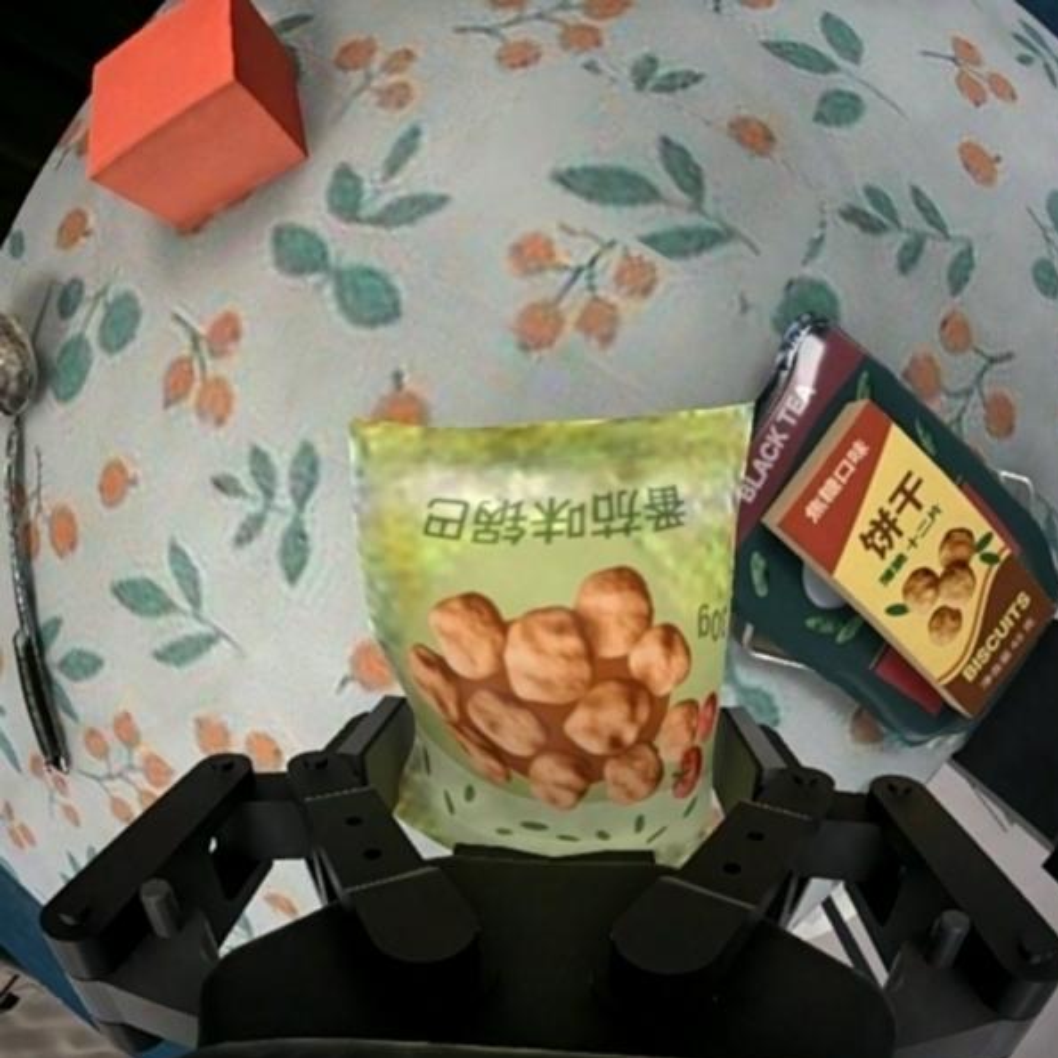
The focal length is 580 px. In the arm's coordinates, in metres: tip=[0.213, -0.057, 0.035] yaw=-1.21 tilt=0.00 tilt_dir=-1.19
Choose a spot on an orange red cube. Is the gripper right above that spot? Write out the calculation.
Orange red cube: pixel (223, 127)
Going straight down, the gripper lands at: (568, 650)
Gap right in the picture ≈ -0.133 m
Gap up in the picture ≈ 0.203 m
Picture right, in the arm's axes = (cos(yaw), sin(yaw)) = (cos(-1.21), sin(-1.21)) = (0.353, -0.936)
Picture up, in the arm's axes = (-sin(yaw), cos(yaw)) = (0.936, 0.353)
Move = gap right * picture right + gap up * picture up = -0.133 * (0.353, -0.936) + 0.203 * (0.936, 0.353) = (0.143, 0.196) m
New position = tip + move = (0.213, -0.057) + (0.143, 0.196) = (0.356, 0.139) m
Distance to move = sqrt(0.143^2 + 0.196^2) = 0.243 m
Lined up (within 0.02 m)? 0.243 >= 0.02, so no
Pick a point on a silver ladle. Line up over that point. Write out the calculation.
Silver ladle: pixel (15, 383)
Going straight down, the gripper lands at: (568, 650)
Gap right in the picture ≈ -0.306 m
Gap up in the picture ≈ 0.127 m
Picture right, in the arm's axes = (cos(yaw), sin(yaw)) = (cos(-1.21), sin(-1.21)) = (0.353, -0.936)
Picture up, in the arm's axes = (-sin(yaw), cos(yaw)) = (0.936, 0.353)
Move = gap right * picture right + gap up * picture up = -0.306 * (0.353, -0.936) + 0.127 * (0.936, 0.353) = (0.011, 0.331) m
New position = tip + move = (0.213, -0.057) + (0.011, 0.331) = (0.224, 0.274) m
Distance to move = sqrt(0.011^2 + 0.331^2) = 0.331 m
Lined up before the move (within 0.02 m)? 0.331 >= 0.02, so no
